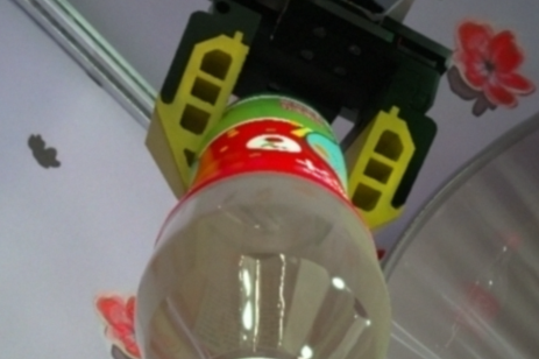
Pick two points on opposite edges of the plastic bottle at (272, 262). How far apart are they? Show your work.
Real size ~ 5.1 cm
Endpoints: (150, 258), (379, 266)
Size in pixels = sqrt((379 - 150)**2 + (266 - 258)**2) = 229 px
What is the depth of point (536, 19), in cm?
72.0
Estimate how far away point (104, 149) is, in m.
0.806
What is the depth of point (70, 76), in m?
0.811
